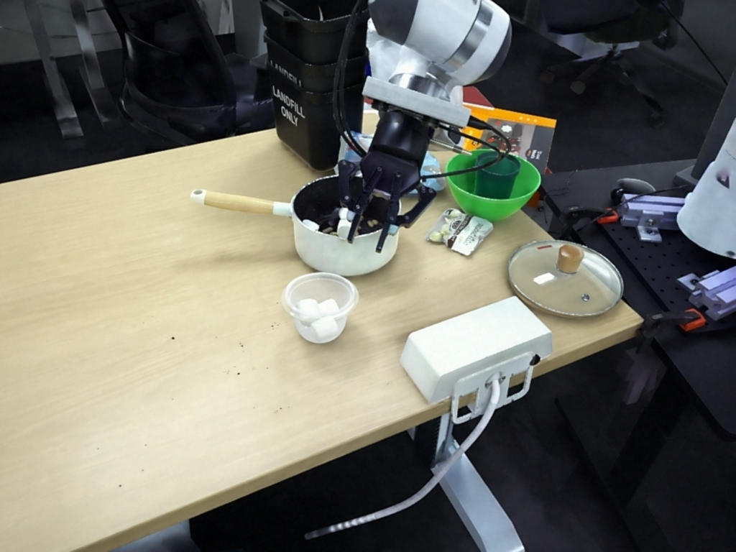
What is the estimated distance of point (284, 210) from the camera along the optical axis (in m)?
0.939

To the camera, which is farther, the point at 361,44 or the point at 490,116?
the point at 490,116

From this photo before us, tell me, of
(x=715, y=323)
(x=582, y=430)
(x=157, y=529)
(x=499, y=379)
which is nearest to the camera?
(x=157, y=529)

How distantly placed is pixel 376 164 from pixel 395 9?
19.3cm

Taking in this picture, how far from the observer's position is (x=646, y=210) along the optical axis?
1046 mm

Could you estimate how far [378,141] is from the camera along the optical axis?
2.651ft

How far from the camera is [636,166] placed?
1.243 metres

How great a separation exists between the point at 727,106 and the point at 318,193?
28.45 inches

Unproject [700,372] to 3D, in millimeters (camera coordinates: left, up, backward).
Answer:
(-456, -133, -855)

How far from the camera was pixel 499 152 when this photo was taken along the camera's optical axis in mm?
841

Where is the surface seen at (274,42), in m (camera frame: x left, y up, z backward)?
(0.159, 0.394, -1.053)

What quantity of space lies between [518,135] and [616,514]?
0.920 meters

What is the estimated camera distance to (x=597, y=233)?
107.9 centimetres

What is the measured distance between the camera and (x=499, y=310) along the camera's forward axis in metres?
0.811

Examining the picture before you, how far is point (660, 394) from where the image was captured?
1191 millimetres

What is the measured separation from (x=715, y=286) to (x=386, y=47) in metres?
0.938

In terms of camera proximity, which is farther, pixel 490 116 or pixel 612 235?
pixel 490 116

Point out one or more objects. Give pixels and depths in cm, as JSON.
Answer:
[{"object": "clear plastic container", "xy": [335, 286], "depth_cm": 84.9}, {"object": "white power strip box", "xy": [506, 338], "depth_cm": 77.4}, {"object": "glass pot lid", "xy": [576, 295], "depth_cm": 88.9}, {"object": "landfill bin", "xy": [290, 65], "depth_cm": 104.2}]
